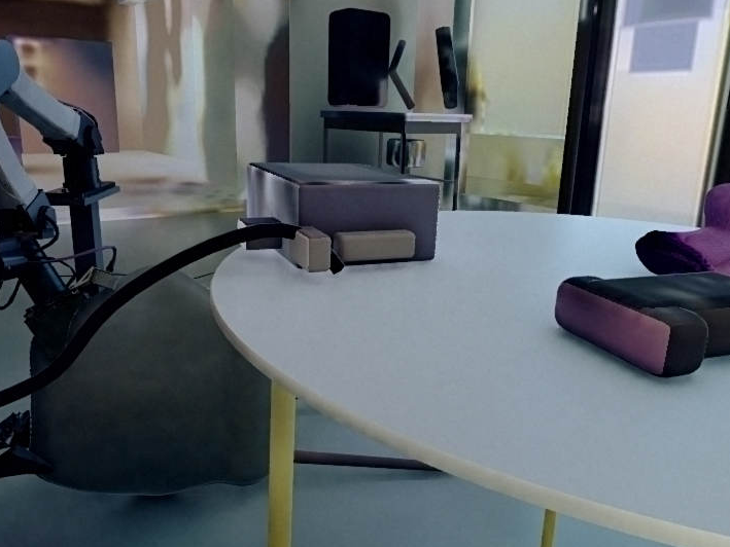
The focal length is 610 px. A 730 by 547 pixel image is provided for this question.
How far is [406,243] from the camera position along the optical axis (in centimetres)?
36.5

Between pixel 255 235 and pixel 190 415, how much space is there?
0.872m

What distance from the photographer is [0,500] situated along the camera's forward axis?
1.213 meters

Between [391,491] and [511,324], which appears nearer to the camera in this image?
[511,324]

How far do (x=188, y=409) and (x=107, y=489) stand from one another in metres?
0.227

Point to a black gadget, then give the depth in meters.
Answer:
(702,315), 0.233 meters

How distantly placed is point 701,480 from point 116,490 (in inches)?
47.23

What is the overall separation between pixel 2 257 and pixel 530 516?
3.488 feet

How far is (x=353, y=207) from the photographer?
35.8 cm

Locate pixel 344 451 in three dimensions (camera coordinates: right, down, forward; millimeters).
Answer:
(-48, 418, 1420)

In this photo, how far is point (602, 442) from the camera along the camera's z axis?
180 millimetres

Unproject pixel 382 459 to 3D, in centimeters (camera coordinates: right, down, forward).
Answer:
(3.8, 40.5, 132.4)

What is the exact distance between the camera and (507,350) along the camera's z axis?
248 mm

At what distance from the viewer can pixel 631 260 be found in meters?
0.422

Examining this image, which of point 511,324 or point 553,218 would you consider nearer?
point 511,324

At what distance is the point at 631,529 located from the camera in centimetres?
14.8

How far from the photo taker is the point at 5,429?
40.38 inches
